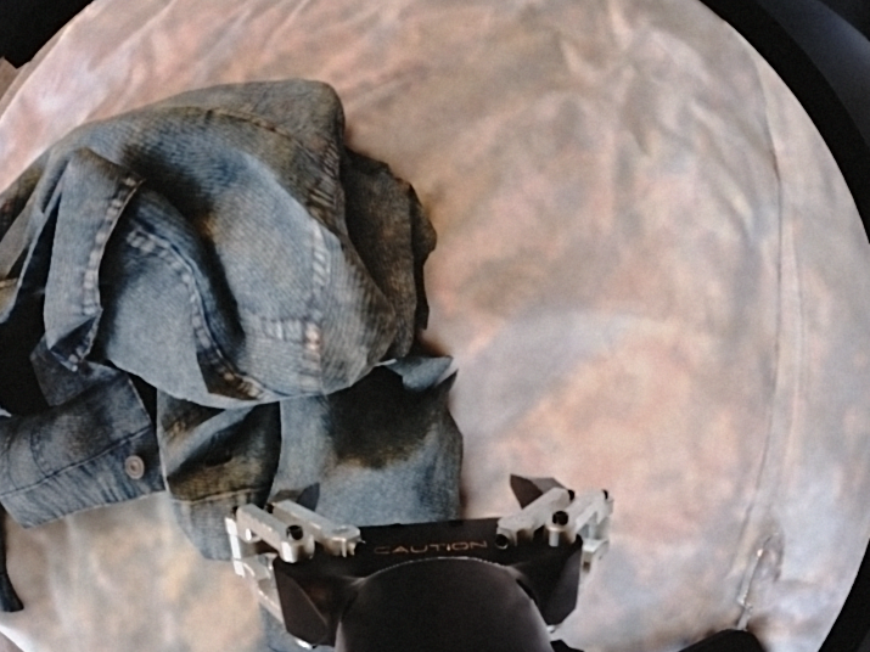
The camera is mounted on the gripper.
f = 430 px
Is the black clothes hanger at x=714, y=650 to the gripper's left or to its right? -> right
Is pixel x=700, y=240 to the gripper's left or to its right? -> right
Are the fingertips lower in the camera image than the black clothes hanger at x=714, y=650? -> no
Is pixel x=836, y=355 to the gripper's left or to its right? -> right
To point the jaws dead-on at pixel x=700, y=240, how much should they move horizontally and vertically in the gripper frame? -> 10.8 inches to the right, 7.1 inches up
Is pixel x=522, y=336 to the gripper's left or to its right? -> right
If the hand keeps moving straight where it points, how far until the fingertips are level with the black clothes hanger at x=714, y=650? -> 0.3 inches
